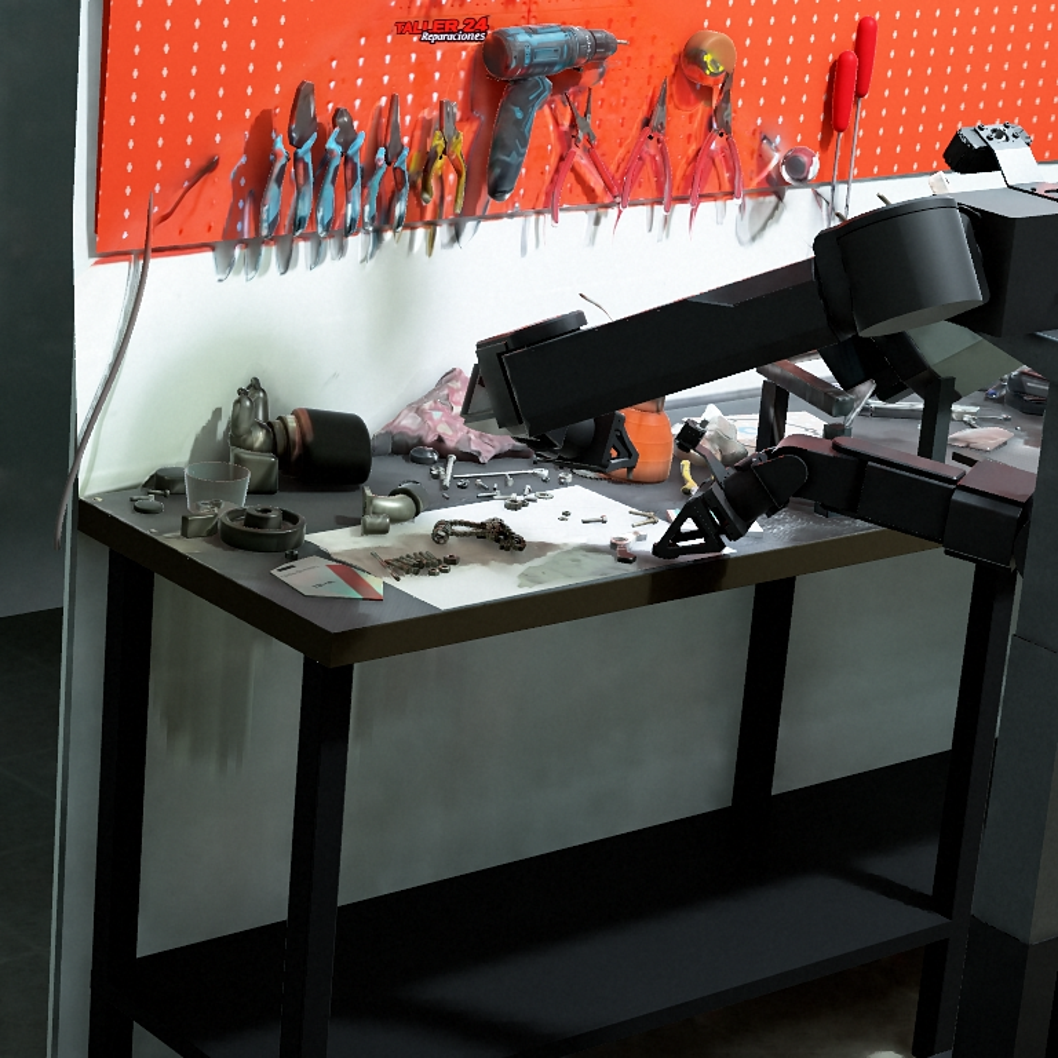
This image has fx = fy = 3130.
[INFO] the blue side cutters at <349, 141> depth: 3.63 m.
[INFO] the dark metal wheel at <240, 532> - width: 0.09 m.
[INFO] distance the blue long nose pliers at <393, 143> to the blue side cutters at <349, 141>: 0.07 m.
